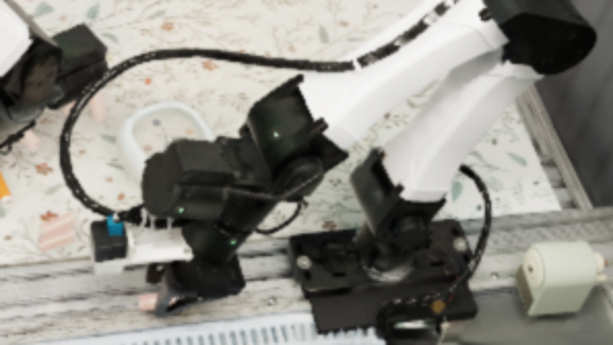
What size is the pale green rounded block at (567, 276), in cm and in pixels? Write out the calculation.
Real size ≈ 9.3 cm
Edges: (516, 281), (600, 273)
Size in the image = √((600 - 516)² + (281 - 273)²) = 84 px
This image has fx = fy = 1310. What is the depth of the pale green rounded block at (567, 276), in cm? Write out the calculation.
Distance from the camera = focal length · real size / size in the image = 1310 · 9.3 / 84 = 145.0 cm
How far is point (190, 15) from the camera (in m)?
1.611
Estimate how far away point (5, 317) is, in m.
1.279
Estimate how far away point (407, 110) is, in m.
1.577
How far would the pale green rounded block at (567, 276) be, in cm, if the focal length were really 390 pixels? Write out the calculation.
Distance from the camera = focal length · real size / size in the image = 390 · 9.3 / 84 = 43.2 cm
